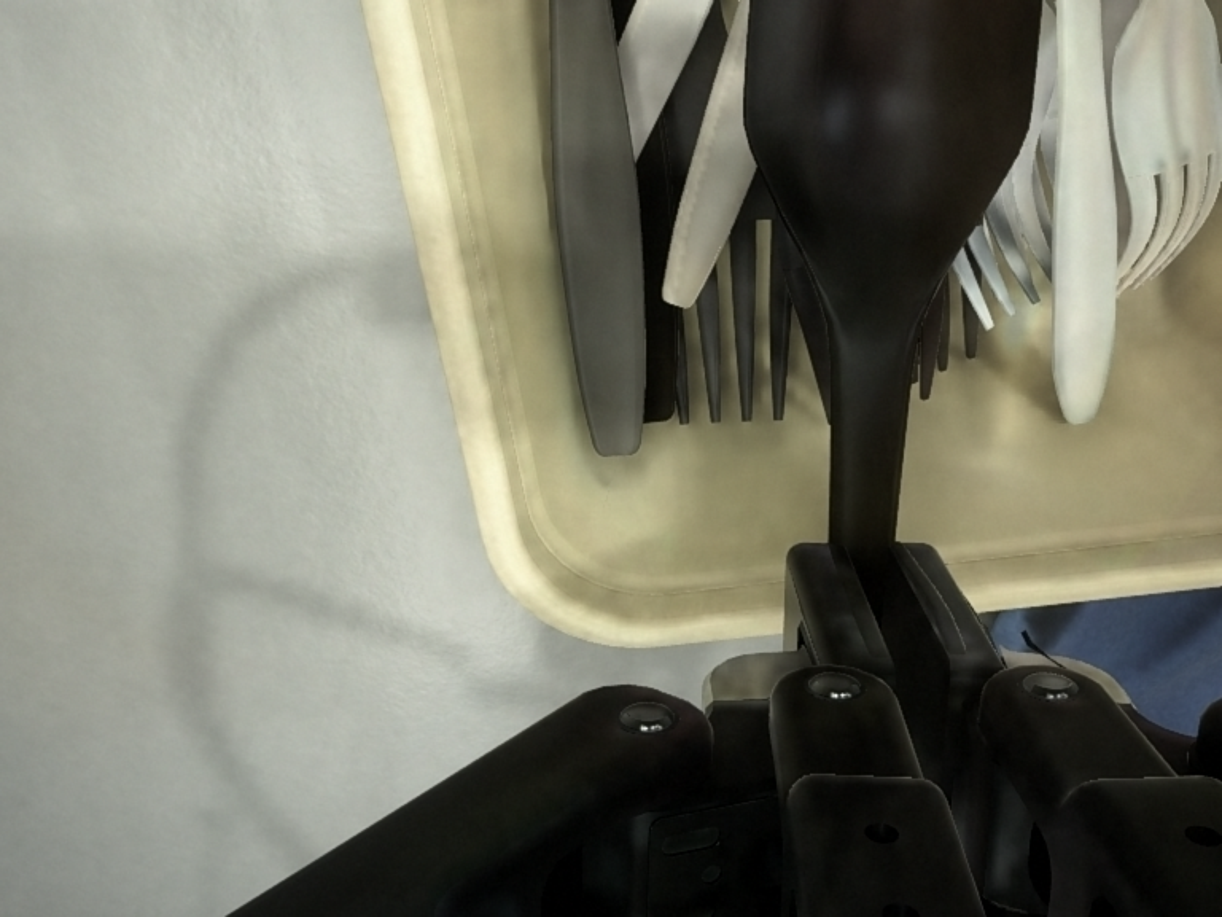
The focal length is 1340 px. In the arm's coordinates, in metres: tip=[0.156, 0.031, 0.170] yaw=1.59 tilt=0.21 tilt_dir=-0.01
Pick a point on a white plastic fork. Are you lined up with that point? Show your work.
White plastic fork: pixel (1159, 102)
Going straight down, the gripper lands at: (784, 322)
Offset right in the picture ≈ 0.055 m
Offset up in the picture ≈ 0.046 m
Picture right, in the arm's axes = (cos(yaw), sin(yaw)) = (cos(1.59), sin(1.59)) = (-0.019, 1.000)
Picture up, in the arm's axes = (-sin(yaw), cos(yaw)) = (-1.000, -0.019)
Move = offset right * picture right + offset up * picture up = 0.055 * (-0.019, 1.000) + 0.046 * (-1.000, -0.019) = (-0.047, 0.054) m
Target = tip + move = (0.156, 0.031) + (-0.047, 0.054) = (0.109, 0.085) m
Distance to move = sqrt((-0.047)^2 + 0.054^2) = 0.072 m
Lined up (within 0.02 m)? 0.072 >= 0.02, so no
